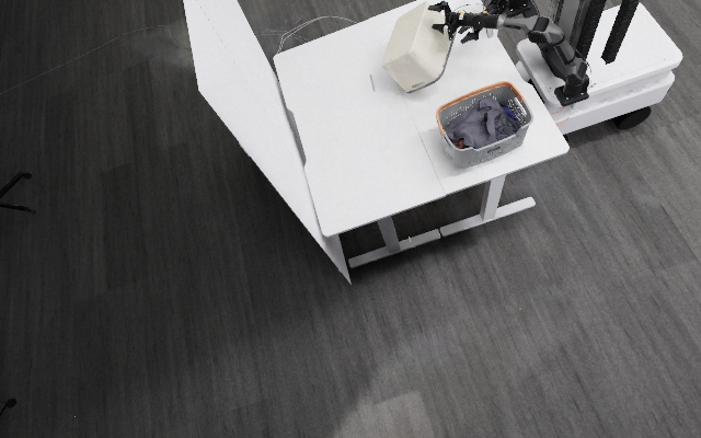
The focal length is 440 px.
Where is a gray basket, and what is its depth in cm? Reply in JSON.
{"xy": [503, 95], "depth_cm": 205.8}
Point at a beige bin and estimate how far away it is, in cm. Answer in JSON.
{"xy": [428, 50], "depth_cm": 206.7}
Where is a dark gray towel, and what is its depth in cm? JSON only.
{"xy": [483, 126], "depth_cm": 204.4}
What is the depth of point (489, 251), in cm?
265.6
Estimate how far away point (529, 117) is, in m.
1.915
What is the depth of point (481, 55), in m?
2.300
